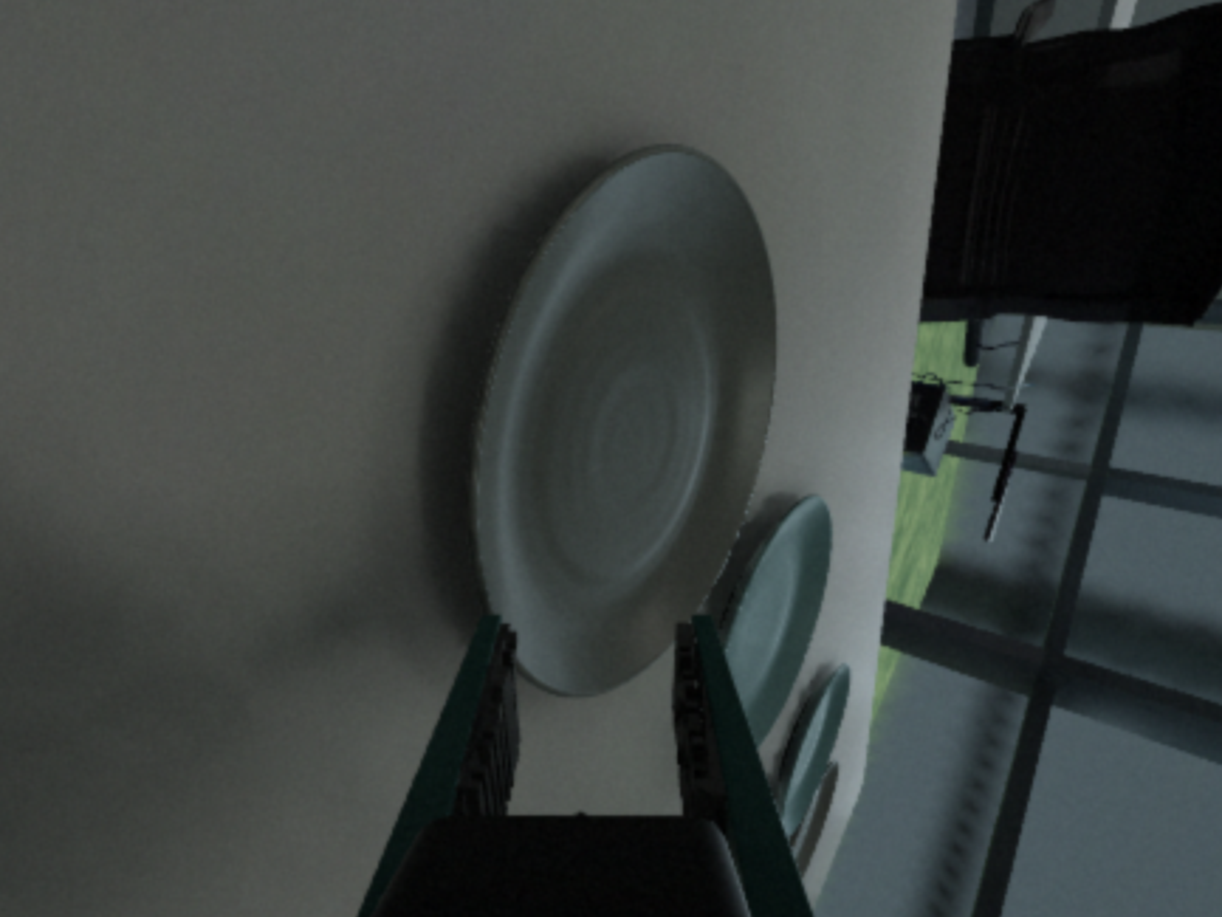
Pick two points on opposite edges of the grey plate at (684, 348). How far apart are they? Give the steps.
Physical size ≈ 17.2 cm
Opposite edges: (553, 693), (689, 146)
Size in pixels = √((689 − 553)² + (693 − 146)²) = 564 px
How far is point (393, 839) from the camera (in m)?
0.084
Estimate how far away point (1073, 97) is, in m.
1.084
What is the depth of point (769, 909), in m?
0.076
